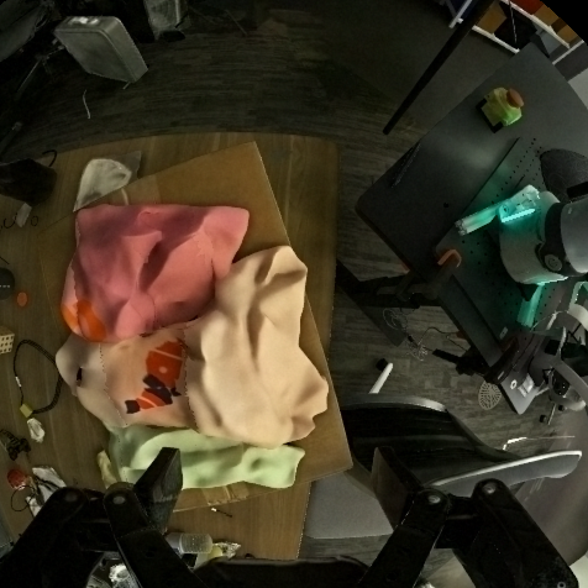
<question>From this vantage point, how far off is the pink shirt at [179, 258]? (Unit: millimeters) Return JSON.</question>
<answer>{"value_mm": 281}</answer>
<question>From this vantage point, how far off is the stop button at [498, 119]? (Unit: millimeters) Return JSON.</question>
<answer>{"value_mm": 458}</answer>
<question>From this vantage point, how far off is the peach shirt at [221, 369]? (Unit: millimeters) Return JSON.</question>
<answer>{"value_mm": 268}</answer>
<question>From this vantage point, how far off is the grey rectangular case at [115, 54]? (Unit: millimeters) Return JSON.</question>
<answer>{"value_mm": 992}</answer>
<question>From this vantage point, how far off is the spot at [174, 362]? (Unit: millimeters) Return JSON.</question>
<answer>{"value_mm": 269}</answer>
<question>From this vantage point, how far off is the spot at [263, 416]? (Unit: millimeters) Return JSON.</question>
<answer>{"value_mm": 272}</answer>
